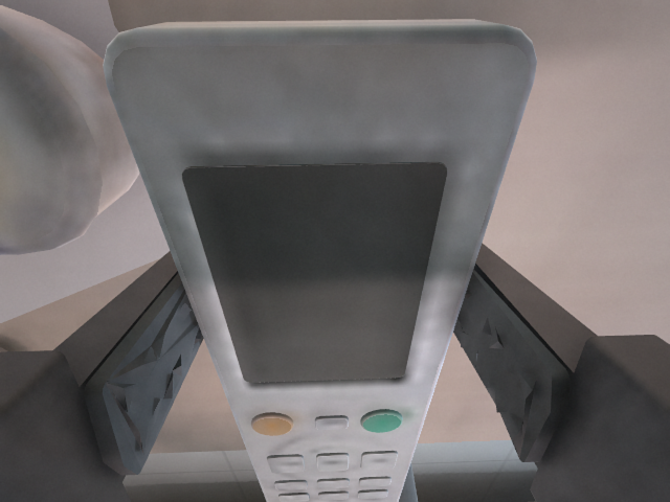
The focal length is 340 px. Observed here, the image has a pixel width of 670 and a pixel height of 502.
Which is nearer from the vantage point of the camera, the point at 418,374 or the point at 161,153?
the point at 161,153

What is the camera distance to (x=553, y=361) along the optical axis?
0.04m

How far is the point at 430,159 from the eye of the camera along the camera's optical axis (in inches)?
1.62

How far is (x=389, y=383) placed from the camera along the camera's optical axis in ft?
0.23

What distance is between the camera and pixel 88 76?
0.283ft

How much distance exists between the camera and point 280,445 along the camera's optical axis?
88mm

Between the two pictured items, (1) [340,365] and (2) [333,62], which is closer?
(2) [333,62]

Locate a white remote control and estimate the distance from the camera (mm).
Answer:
[288, 264], 50 mm

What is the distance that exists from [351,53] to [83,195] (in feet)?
0.27

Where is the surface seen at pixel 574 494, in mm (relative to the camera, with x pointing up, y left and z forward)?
(-26, -26, 36)

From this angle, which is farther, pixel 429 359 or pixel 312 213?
pixel 429 359

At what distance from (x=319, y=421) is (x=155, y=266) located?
0.05 m

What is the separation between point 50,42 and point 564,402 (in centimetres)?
12.4

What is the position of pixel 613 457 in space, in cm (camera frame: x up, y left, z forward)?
(-1.9, -2.5, 3.1)

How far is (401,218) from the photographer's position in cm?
4.6

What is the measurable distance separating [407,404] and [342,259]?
0.05 metres

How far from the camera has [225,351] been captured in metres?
0.06

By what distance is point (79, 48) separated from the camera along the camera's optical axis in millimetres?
90
